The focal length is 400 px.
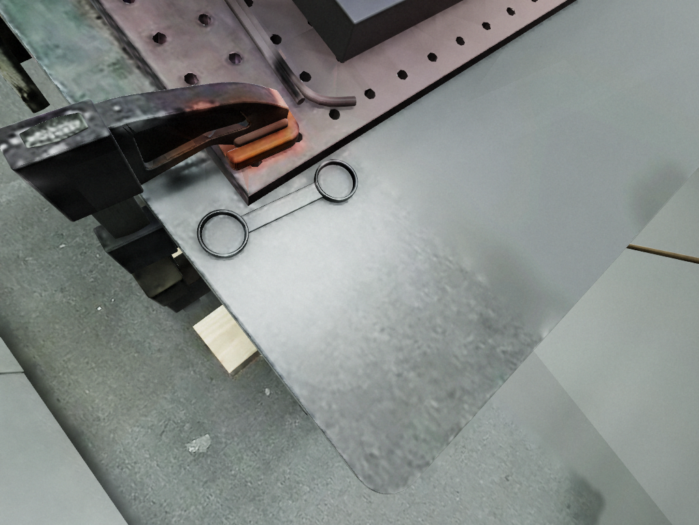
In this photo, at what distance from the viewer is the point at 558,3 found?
0.909ft

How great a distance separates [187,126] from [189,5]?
0.295 feet

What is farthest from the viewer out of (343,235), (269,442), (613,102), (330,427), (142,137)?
(269,442)

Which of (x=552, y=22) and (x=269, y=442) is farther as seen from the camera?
(x=269, y=442)

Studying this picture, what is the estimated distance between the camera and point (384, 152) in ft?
0.748

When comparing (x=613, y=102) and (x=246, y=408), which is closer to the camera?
(x=613, y=102)

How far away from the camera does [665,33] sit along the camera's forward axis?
32.2 centimetres

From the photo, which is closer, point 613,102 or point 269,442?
point 613,102

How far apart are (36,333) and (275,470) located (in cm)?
65.0

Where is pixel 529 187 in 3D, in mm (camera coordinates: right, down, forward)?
(112, -47, 249)

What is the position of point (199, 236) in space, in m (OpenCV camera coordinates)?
(-0.070, -0.012, 0.186)

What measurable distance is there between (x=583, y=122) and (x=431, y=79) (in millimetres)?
121

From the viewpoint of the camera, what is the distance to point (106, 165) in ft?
0.469

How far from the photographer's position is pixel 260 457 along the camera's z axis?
98.7cm

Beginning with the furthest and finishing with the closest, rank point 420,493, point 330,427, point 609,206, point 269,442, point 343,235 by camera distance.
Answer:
point 420,493 → point 269,442 → point 609,206 → point 343,235 → point 330,427

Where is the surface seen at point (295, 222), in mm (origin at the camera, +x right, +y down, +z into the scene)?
(-28, -20, 205)

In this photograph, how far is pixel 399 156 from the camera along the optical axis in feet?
0.754

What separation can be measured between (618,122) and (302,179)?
0.773 ft

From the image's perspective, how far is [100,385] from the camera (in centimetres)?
93.4

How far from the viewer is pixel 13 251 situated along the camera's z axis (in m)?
0.951

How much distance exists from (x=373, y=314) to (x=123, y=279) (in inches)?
38.68

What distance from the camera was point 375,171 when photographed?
8.80 inches

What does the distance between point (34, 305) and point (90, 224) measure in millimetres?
225
